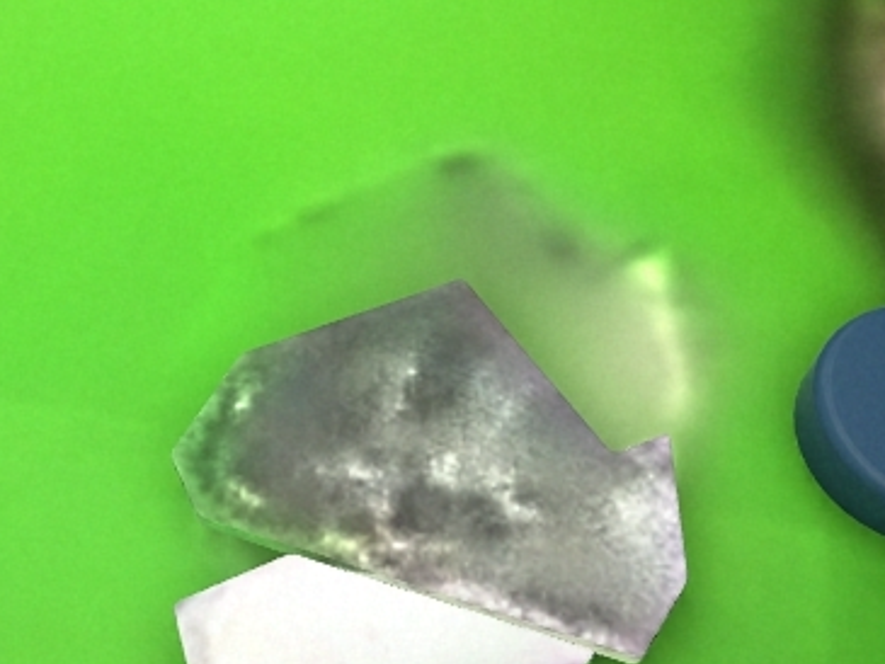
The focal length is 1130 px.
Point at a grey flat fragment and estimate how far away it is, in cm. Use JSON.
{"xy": [515, 476], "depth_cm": 14.9}
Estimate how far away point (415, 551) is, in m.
0.144
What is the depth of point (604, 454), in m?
0.151
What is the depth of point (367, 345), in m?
0.160
